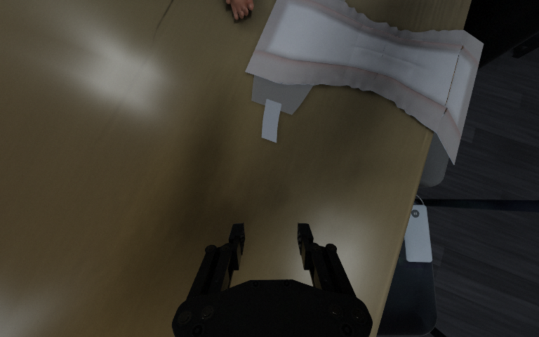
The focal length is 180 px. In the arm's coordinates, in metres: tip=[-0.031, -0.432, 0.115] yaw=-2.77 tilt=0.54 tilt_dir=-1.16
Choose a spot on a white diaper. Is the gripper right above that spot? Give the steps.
White diaper: pixel (407, 58)
Going straight down, the gripper lands at: (271, 219)
Error right in the image ~ 0.185 m
Error up in the image ~ 0.212 m
Image right, in the arm's axes = (cos(yaw), sin(yaw)) = (cos(-2.77), sin(-2.77)) = (-0.932, -0.363)
Image up, in the arm's axes = (-sin(yaw), cos(yaw)) = (0.363, -0.932)
Move = error right * image right + error up * image up = 0.185 * (-0.932, -0.363) + 0.212 * (0.363, -0.932) = (-0.095, -0.265) m
Goal = tip + move = (-0.031, -0.432) + (-0.095, -0.265) = (-0.126, -0.697) m
Distance to move = sqrt((-0.095)**2 + (-0.265)**2) = 0.282 m
Lined up (within 0.02 m)? 0.282 >= 0.02, so no
